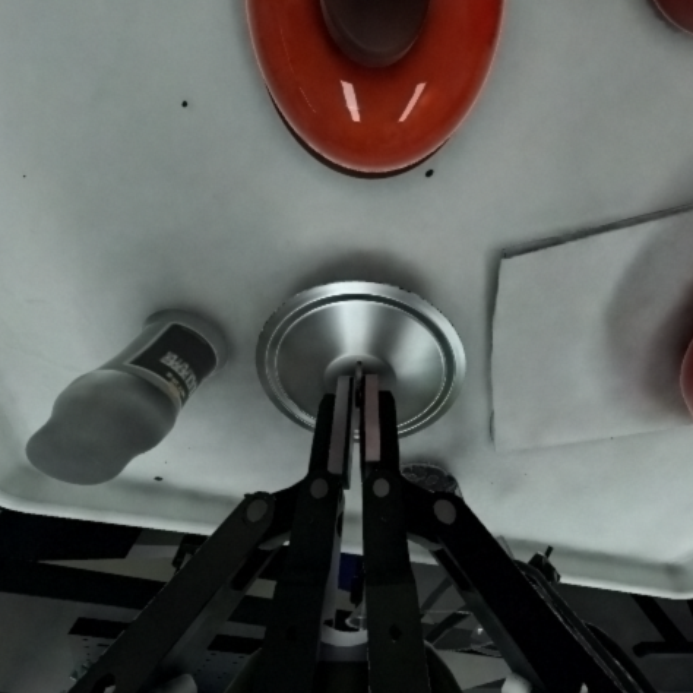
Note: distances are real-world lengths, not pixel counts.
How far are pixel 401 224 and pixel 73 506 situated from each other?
299 mm

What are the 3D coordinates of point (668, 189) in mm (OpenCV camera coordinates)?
(131, -64, 92)

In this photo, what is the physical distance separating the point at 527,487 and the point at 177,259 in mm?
288

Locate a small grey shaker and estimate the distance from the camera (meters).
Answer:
(126, 424), 0.112 meters

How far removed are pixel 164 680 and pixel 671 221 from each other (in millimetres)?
220

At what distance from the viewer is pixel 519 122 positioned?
3.40 inches

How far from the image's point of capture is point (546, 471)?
20.8 cm

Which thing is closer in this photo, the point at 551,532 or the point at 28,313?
the point at 28,313

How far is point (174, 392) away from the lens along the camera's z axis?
0.423 ft

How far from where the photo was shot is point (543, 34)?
73 millimetres

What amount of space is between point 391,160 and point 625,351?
0.16 meters

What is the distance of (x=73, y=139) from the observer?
0.11 m

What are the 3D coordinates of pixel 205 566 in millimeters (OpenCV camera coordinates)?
(-35, 56, 83)

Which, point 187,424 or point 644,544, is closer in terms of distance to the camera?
point 187,424

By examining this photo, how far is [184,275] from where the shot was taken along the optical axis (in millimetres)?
139

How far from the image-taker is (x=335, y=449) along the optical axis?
0.10 metres

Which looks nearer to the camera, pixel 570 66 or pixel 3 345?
pixel 570 66

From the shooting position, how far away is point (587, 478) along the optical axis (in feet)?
0.69
